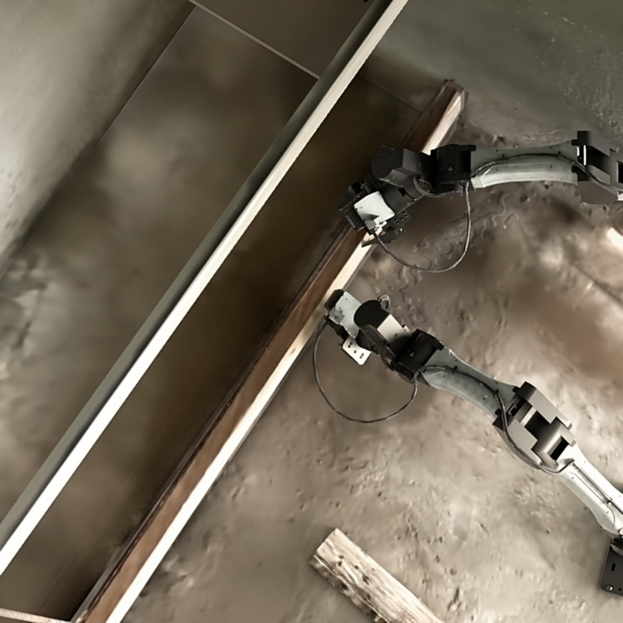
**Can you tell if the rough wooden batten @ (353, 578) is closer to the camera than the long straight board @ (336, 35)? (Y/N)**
N

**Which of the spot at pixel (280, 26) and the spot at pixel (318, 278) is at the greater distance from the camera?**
the spot at pixel (318, 278)

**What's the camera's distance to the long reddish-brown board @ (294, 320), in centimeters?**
243 centimetres

